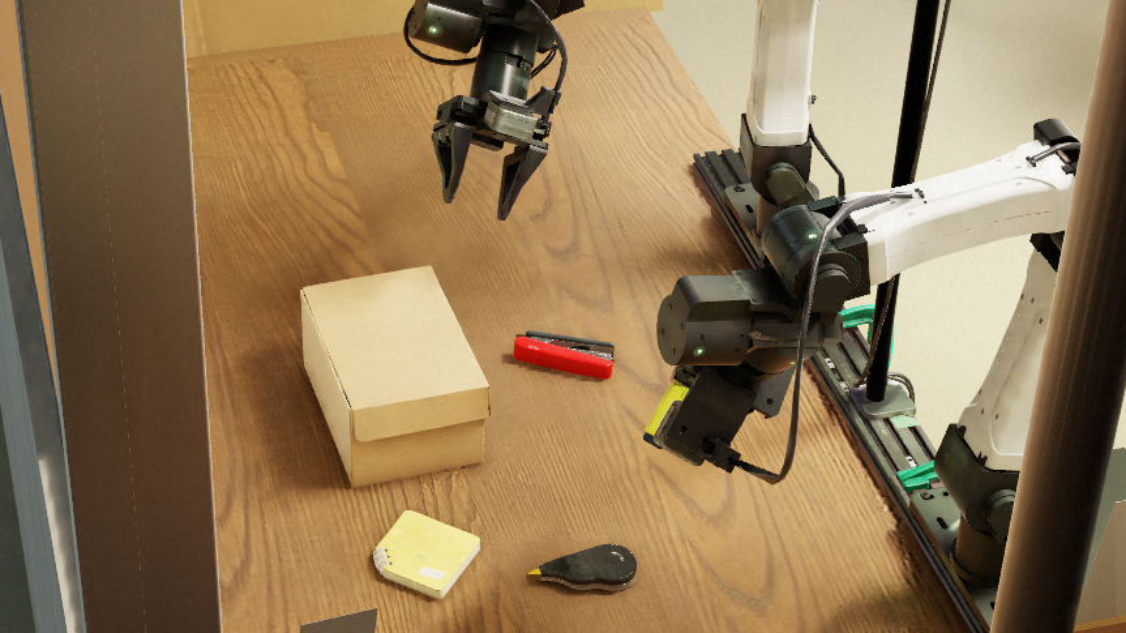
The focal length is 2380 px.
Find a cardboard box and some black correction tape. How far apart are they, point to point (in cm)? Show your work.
Cardboard box: pixel (362, 325), depth ~ 234.4 cm
Black correction tape: pixel (617, 569), depth ~ 218.1 cm
Offset across the image ~ 31.4 cm
Depth offset = 234.4 - 218.1 = 16.3 cm
Distance = sqrt(offset across the image**2 + depth offset**2) = sqrt(31.4**2 + 16.3**2) = 35.4 cm
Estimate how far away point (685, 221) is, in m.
2.65
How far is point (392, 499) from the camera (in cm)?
228.4
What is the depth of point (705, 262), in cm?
258.8
